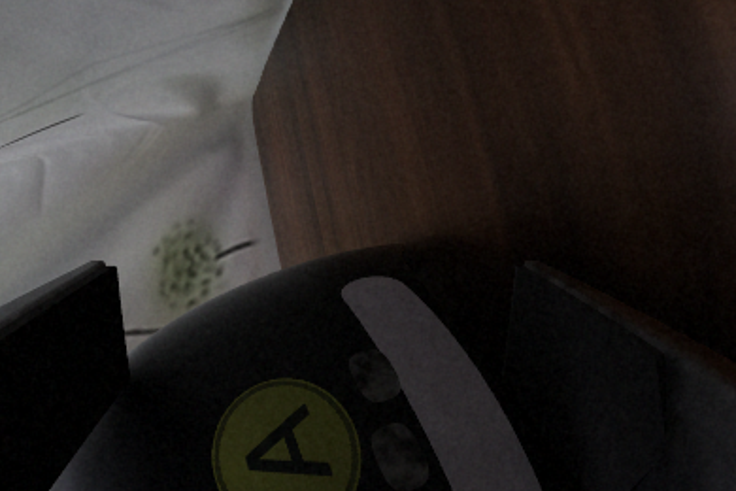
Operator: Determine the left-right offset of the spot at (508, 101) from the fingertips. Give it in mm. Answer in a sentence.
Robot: Taken left-right from the claw, the spot at (508, 101) is located 46mm to the right.
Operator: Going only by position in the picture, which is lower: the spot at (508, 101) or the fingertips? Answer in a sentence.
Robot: In the picture, the fingertips appear lower than the spot at (508, 101).
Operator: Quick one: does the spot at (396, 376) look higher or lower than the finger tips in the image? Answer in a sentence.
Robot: The spot at (396, 376) is lower in the image.
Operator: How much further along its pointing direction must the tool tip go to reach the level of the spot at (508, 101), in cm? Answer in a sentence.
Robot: Counting only the direction the gripper points, the spot at (508, 101) is ahead of the jaw tips by 1.1cm.
